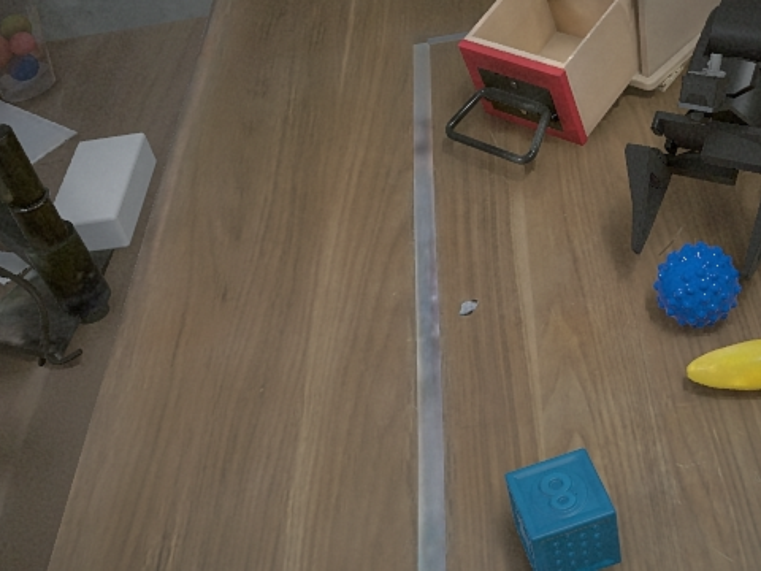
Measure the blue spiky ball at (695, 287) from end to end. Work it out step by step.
Real size ≈ 5.9 cm
Opposite edges: (670, 317), (724, 254)
Size in pixels = √((724 − 670)² + (317 − 254)²) = 83 px
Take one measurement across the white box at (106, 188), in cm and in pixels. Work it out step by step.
Real size ≈ 8.3 cm
Opposite edges: (65, 175), (143, 200)
Size in pixels = √((143 − 65)² + (200 − 175)²) = 82 px
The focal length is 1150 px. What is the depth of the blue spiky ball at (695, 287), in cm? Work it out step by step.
Distance = focal length × real size / size in pixels = 1150 × 5.9 / 83 = 81.7 cm
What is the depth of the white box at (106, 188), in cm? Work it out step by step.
Distance = focal length × real size / size in pixels = 1150 × 8.3 / 82 = 116.4 cm
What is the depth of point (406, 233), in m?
0.989
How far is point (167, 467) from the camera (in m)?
0.838
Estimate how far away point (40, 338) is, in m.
1.007
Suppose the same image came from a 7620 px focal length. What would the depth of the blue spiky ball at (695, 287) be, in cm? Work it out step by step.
Distance = focal length × real size / size in pixels = 7620 × 5.9 / 83 = 541.7 cm
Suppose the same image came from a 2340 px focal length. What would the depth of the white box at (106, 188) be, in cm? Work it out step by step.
Distance = focal length × real size / size in pixels = 2340 × 8.3 / 82 = 236.9 cm
